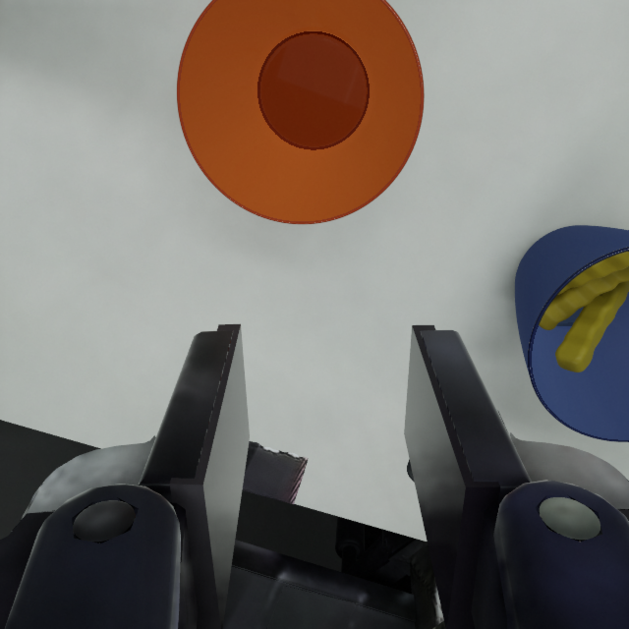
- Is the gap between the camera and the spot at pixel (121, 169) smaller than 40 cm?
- yes
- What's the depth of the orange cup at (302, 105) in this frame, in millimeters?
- 268 mm.
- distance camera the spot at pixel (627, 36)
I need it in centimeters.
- I'd say 25.3 cm.
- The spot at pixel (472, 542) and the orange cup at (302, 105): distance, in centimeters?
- I'd say 23.3 cm.
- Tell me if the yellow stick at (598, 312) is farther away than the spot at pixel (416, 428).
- yes
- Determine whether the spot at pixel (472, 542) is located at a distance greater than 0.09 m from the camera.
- no
